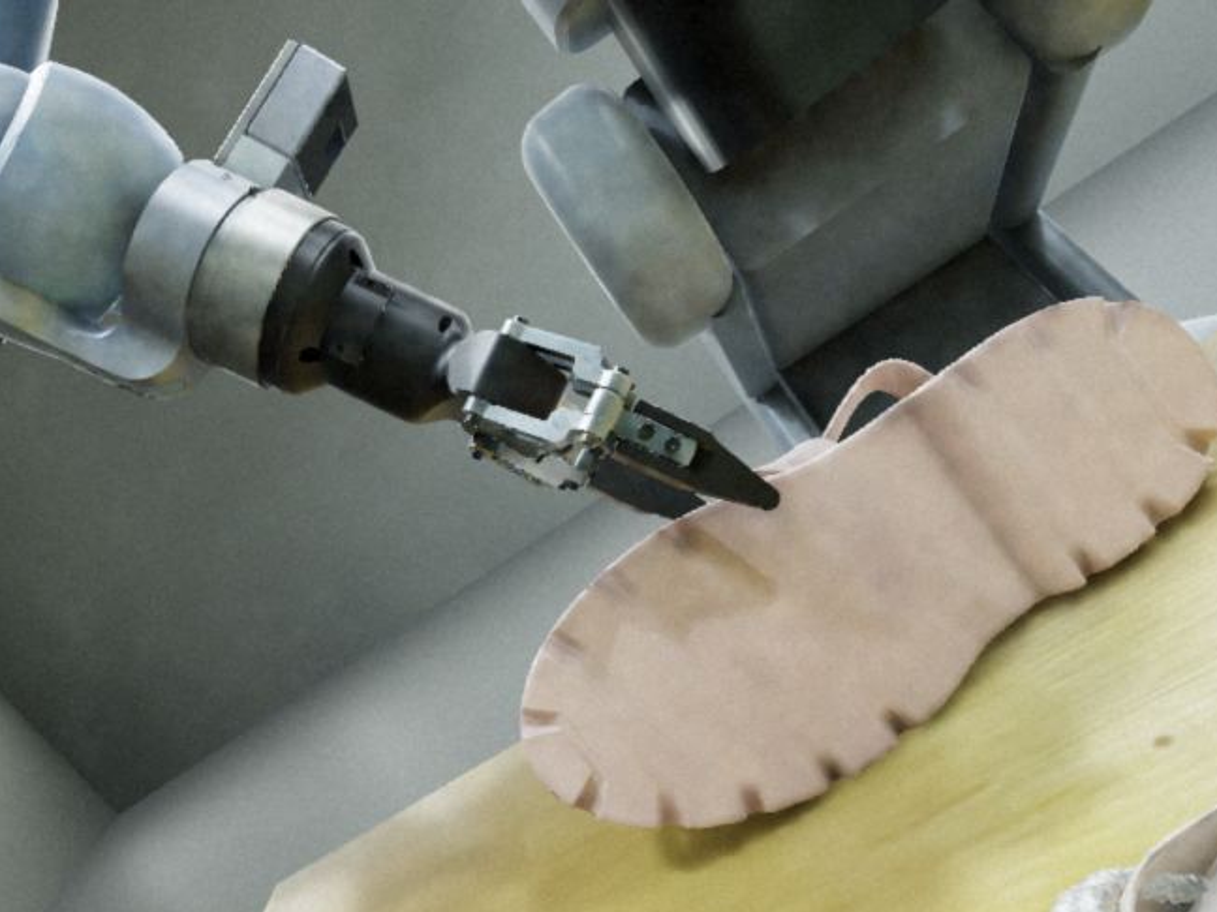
gripper aperture needed for the pink platform sandal in centimeters? No need to be exact.
12

Checking: how far is the pink platform sandal from my camera right now in centimeters? No need to be exact.
35

The pink platform sandal — how long is it in centimeters? No need to be exact.
29

